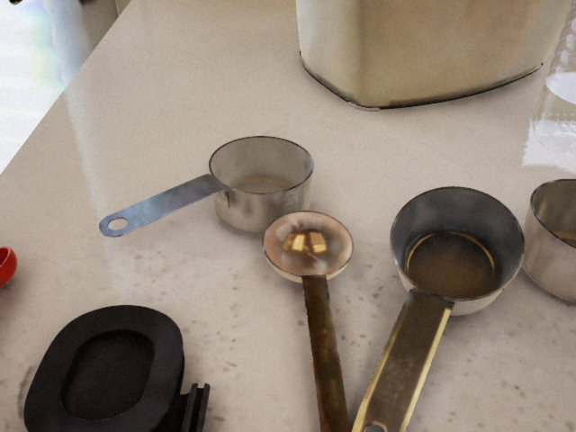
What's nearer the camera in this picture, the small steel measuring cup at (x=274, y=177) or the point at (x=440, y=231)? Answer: point at (x=440, y=231)
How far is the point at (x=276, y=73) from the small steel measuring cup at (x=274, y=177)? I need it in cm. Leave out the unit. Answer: 16
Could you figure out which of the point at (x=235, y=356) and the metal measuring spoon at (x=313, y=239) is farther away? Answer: metal measuring spoon at (x=313, y=239)
